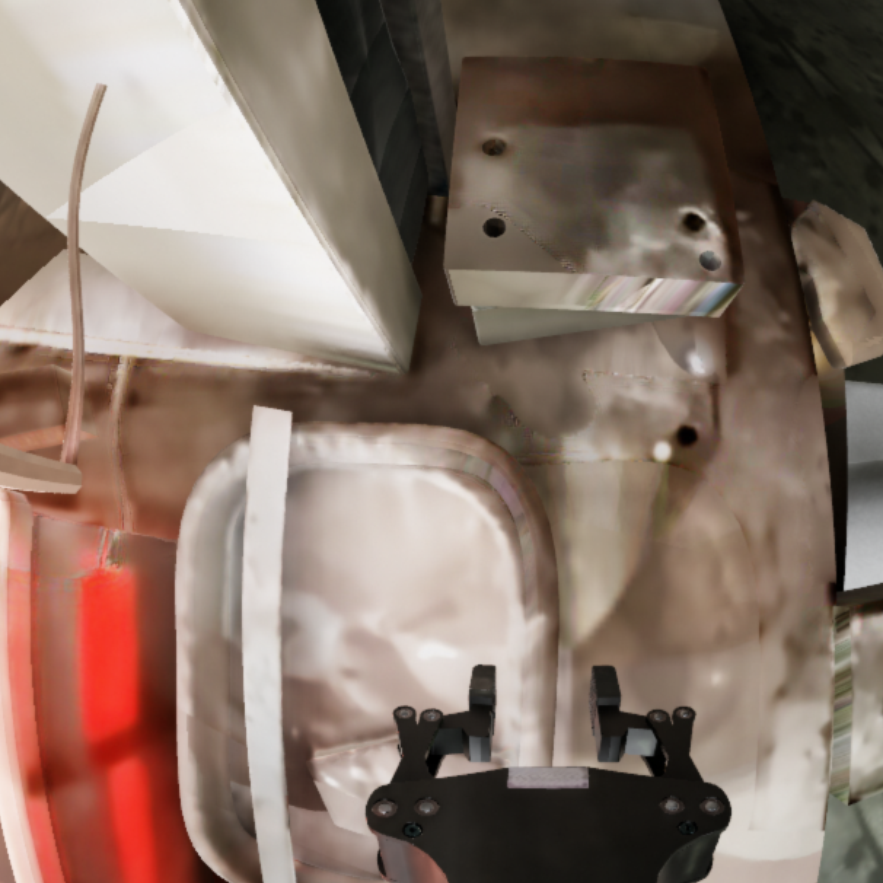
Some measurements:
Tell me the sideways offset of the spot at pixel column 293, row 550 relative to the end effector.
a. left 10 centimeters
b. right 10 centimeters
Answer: a
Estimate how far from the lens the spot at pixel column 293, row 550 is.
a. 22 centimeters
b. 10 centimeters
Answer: a
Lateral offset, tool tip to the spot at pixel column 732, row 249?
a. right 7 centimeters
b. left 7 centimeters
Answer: a
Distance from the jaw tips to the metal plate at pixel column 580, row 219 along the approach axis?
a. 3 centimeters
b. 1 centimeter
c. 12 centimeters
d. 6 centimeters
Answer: d
